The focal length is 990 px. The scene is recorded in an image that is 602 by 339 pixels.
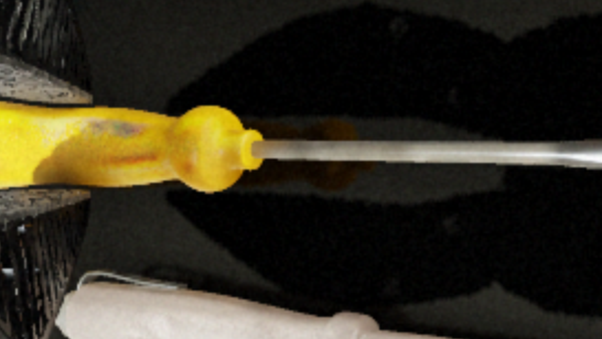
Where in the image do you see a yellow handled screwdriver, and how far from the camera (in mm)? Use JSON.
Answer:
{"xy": [45, 144], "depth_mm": 190}

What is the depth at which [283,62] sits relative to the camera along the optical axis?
0.191m

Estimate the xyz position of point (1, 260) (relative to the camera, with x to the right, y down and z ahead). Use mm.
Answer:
(-45, 14, 151)

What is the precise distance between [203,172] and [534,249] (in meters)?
0.057

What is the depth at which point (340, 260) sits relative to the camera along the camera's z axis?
0.183m

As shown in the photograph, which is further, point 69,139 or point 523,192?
point 69,139

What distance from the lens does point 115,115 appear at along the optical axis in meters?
0.183

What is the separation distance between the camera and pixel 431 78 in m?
0.173

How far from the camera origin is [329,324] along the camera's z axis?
172mm

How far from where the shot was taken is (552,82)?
0.160 m

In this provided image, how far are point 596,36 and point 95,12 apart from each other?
0.113m

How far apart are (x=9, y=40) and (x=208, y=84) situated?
54 millimetres

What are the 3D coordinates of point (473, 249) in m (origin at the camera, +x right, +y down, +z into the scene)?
(0.030, 0.014, 0.167)

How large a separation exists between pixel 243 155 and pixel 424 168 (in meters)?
0.032

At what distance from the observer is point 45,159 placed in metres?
0.190

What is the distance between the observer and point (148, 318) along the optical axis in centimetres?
19.0

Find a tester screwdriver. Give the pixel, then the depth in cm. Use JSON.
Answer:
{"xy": [87, 318], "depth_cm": 19.8}
